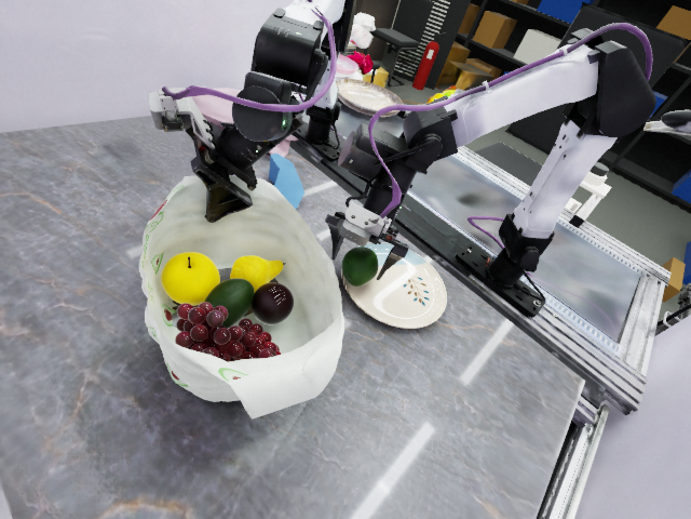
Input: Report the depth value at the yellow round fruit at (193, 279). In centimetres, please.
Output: 47.6 centimetres
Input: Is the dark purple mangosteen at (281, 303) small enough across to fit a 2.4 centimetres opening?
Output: nope
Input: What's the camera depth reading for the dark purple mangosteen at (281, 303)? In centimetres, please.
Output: 49.4 centimetres
